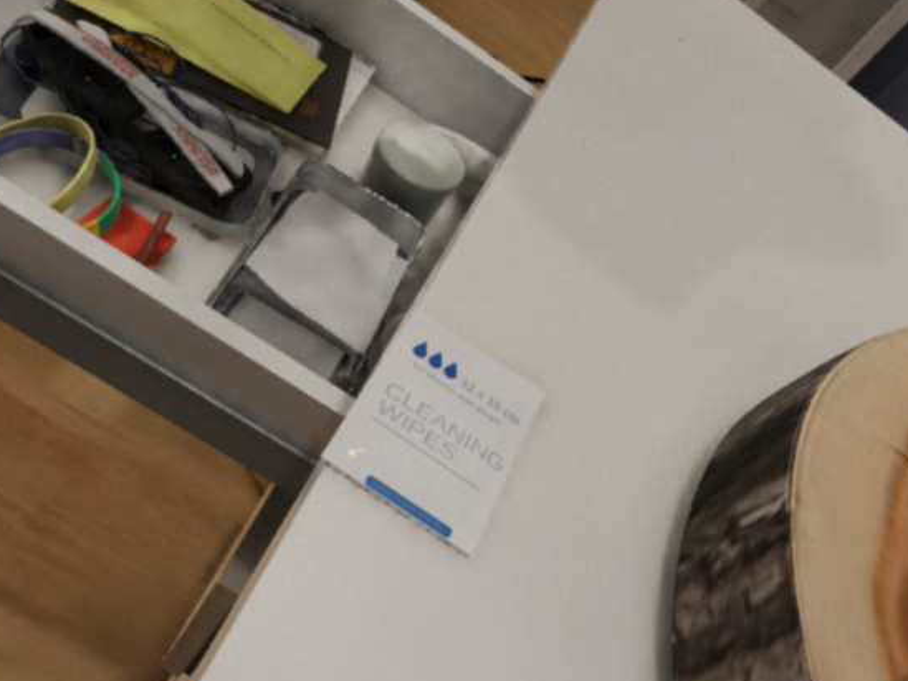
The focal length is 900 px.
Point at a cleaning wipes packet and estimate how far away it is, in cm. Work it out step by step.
Position in the image: (452, 422)
Endpoints: (368, 382), (507, 472)
Apparent size = √((507 - 368)² + (472 - 382)²) = 166 px
Physical size ≈ 5.4 cm
Depth = focal length · physical size / apparent size = 900 · 5.4 / 166 = 29.3 cm
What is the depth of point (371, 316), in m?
0.486
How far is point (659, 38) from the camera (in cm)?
50.5
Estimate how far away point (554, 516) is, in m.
0.297
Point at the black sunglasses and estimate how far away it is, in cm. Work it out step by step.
Position in the image: (209, 162)
Endpoints: (31, 12), (232, 201)
Apparent size = √((232 - 31)² + (201 - 12)²) = 276 px
Physical size ≈ 13.8 cm
Depth = focal length · physical size / apparent size = 900 · 13.8 / 276 = 45.0 cm
